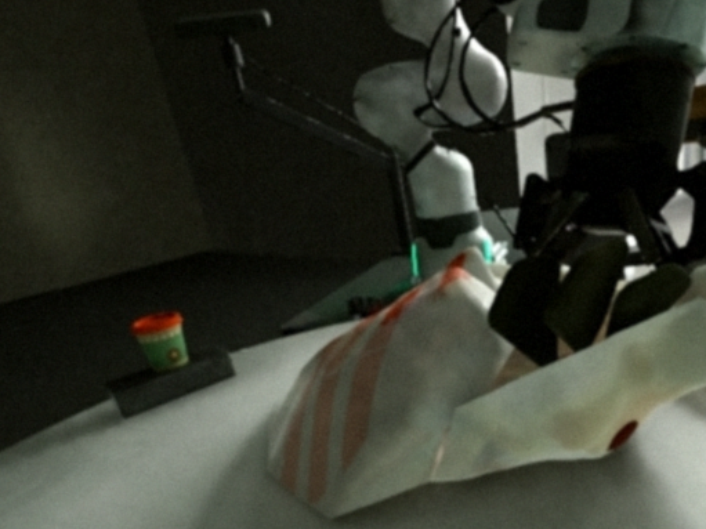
From where the picture was taken, the dark rectangular block at [127, 394] is about 0.588 meters away.
In camera coordinates, the white plastic bag at [355, 435] has a depth of 0.342 meters.
The vector from the dark rectangular block at [127, 394] to the white plastic bag at [355, 435] has a length of 0.339 meters.
Relative to the camera, the spot at pixel [354, 449] sits at a depth of 0.338 meters.
The distance from the camera to the spot at pixel [514, 2] comes out to 0.416 meters.
When the spot at pixel [409, 515] and the spot at pixel [550, 191] are compared by camera distance, the farther is the spot at pixel [550, 191].
